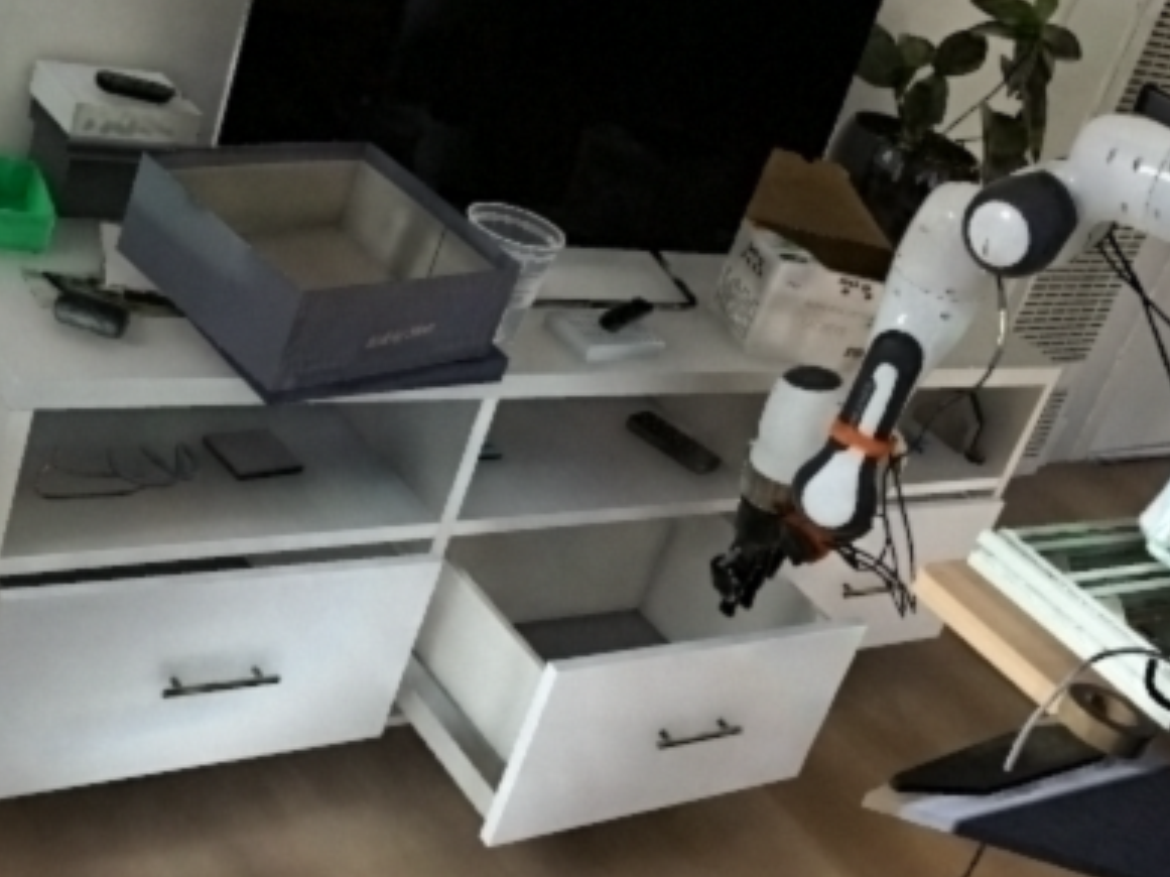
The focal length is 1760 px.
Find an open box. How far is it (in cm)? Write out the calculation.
Pixel: (273, 255)
Endpoints: (142, 273), (510, 254)
Size in the image = sqrt((510 - 142)^2 + (273 - 254)^2) = 368 px
Actual size ≈ 38.3 cm
Depth = focal length * actual size / size in the image = 1760 * 38.3 / 368 = 183.2 cm
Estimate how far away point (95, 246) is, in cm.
190.7
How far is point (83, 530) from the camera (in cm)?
178.6
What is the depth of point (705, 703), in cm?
213.1
